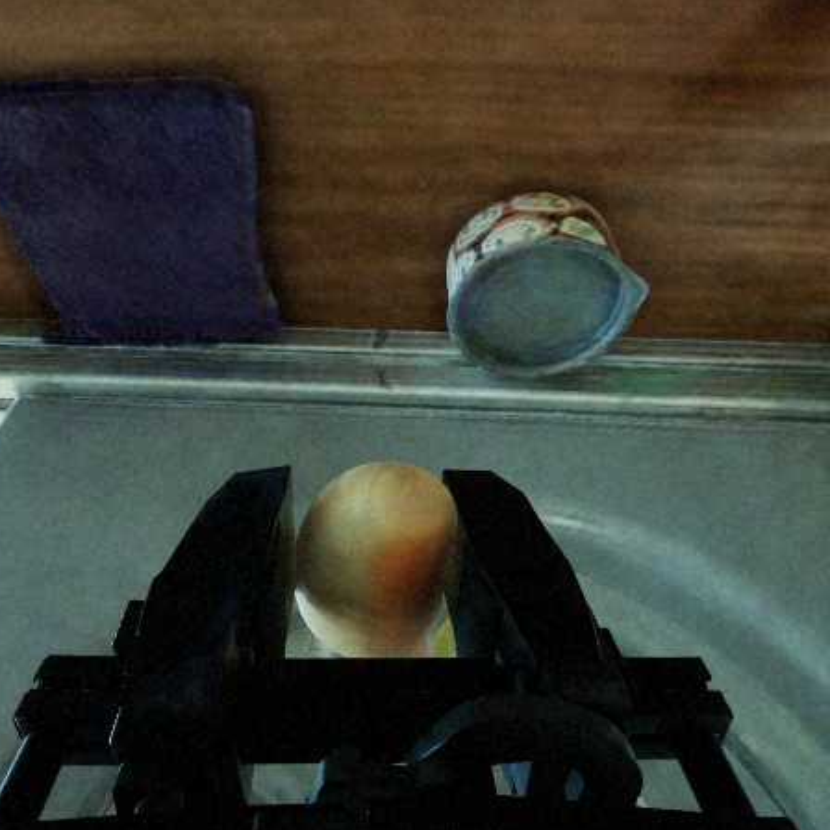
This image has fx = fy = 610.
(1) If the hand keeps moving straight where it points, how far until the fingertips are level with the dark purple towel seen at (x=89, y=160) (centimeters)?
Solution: roughly 12.3cm
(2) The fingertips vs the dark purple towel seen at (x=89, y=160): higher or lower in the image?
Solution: lower
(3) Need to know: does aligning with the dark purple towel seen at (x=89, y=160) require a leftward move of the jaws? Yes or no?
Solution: yes
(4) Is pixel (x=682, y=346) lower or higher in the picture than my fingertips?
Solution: higher
